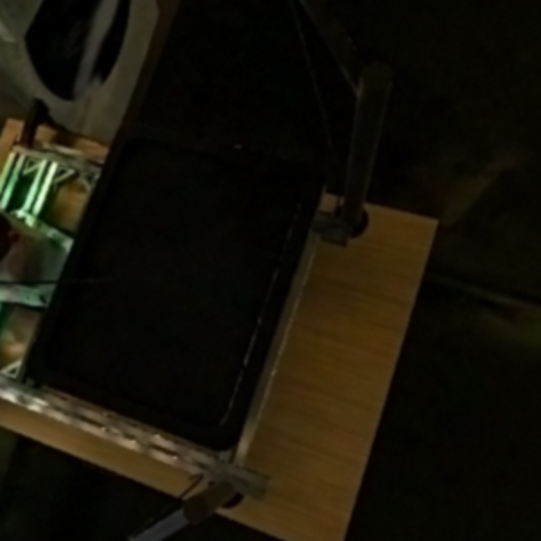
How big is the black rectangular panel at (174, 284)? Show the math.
Real span ≈ 46.5 cm
Endpoints: (127, 416), (225, 143)
Span in pixels = sqrt((225 - 127)^2 + (416 - 143)^2) = 290 px
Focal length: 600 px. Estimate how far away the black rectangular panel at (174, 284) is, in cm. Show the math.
Distance from the camera = focal length * real span / span in pixels = 600 * 46.5 / 290 = 96.2 cm
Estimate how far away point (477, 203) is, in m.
1.86
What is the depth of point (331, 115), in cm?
200.7
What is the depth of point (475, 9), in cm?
198.4
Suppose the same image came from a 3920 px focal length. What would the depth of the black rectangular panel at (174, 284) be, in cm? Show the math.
Distance from the camera = focal length * real span / span in pixels = 3920 * 46.5 / 290 = 628.6 cm
